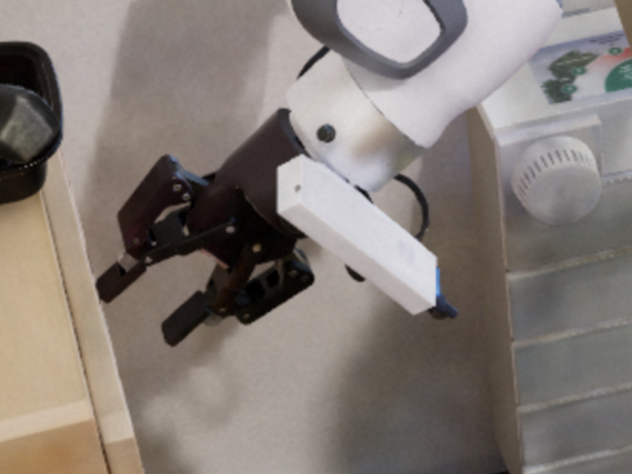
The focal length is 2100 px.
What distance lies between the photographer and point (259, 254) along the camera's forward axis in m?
1.364

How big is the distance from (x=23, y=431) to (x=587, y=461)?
2.448ft

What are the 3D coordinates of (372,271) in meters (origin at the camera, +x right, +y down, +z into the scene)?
(0.034, 0.021, 1.287)

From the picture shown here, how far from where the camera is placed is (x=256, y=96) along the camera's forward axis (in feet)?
5.515

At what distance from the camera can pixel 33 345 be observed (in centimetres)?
126.2

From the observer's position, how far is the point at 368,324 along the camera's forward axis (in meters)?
1.857

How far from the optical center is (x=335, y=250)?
127.1cm

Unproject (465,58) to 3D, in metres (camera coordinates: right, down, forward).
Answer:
(0.091, -0.109, 1.274)

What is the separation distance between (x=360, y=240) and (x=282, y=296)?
139mm

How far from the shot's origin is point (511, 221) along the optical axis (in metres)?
1.641

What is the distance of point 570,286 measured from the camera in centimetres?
169.4

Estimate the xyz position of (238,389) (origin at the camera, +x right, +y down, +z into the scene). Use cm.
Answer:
(-6.9, 13.6, 187.5)

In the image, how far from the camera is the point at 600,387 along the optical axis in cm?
177.1

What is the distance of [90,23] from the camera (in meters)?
1.609
